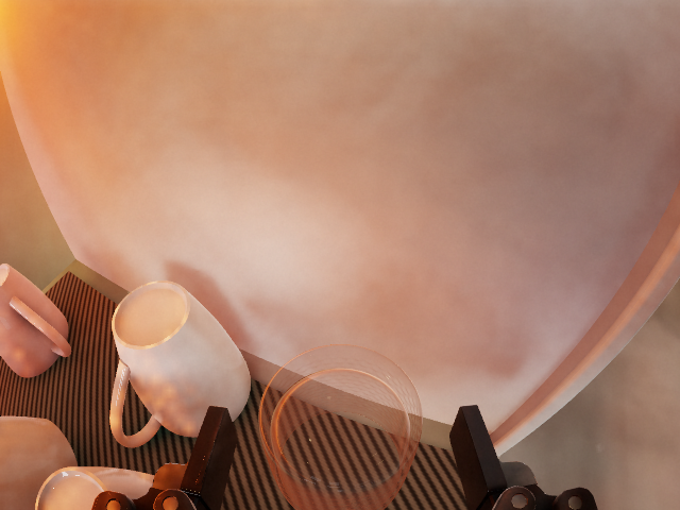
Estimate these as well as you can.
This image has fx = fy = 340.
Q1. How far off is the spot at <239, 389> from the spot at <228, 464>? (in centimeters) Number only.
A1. 9.3

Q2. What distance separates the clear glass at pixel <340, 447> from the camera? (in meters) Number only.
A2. 0.103

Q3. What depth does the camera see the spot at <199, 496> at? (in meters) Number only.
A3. 0.075

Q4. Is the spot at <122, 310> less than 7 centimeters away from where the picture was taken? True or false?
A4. false

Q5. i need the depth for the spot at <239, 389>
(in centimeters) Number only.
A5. 19.2

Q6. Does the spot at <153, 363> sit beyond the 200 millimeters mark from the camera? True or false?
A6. false

